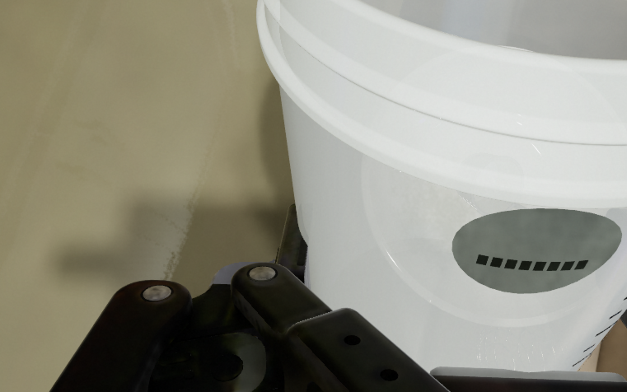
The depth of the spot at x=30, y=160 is 24.4 centimeters.
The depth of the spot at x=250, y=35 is 25.8 centimeters.
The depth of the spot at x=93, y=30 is 25.5 centimeters.
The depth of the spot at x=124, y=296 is 11.2 centimeters.
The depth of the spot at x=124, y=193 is 24.4 centimeters.
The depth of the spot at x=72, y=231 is 24.1 centimeters.
